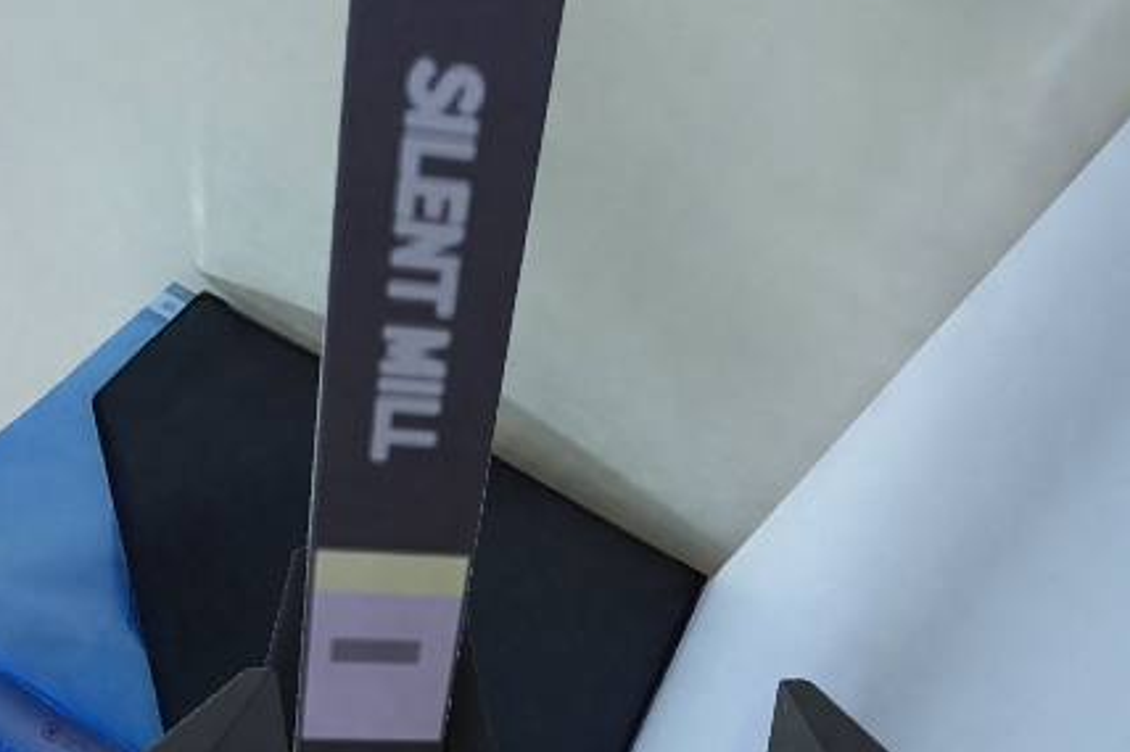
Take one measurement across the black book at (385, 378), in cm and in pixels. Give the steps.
Real span ≈ 2.7 cm
Opposite edges: (319, 374), (501, 387)
Span in pixels = √((501 - 319)² + (387 - 374)²) = 182 px
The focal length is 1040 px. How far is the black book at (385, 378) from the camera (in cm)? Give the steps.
Depth = focal length · real span / span in pixels = 1040 · 2.7 / 182 = 15.4 cm
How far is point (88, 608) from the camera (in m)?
0.481
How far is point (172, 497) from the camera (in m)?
0.515
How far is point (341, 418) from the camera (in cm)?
15.6
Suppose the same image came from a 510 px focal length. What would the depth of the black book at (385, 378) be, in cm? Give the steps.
Depth = focal length · real span / span in pixels = 510 · 2.7 / 182 = 7.6 cm
